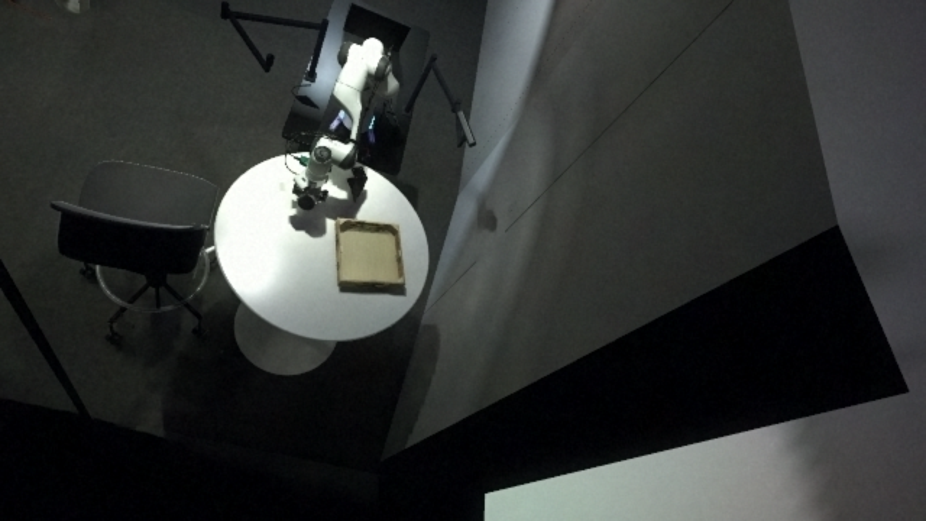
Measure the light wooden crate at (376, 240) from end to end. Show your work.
True span ≈ 29.3 cm
Opposite edges: (335, 251), (402, 254)
Apparent span = √((402 - 335)² + (254 - 251)²) = 67 px
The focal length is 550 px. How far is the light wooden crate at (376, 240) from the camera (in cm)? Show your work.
Distance = focal length · true span / apparent span = 550 · 29.3 / 67 = 240.5 cm
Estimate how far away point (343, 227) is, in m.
2.419
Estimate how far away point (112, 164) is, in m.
2.421
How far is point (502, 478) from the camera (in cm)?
183.8
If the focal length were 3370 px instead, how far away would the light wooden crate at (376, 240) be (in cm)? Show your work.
Distance = focal length · true span / apparent span = 3370 · 29.3 / 67 = 1473.7 cm
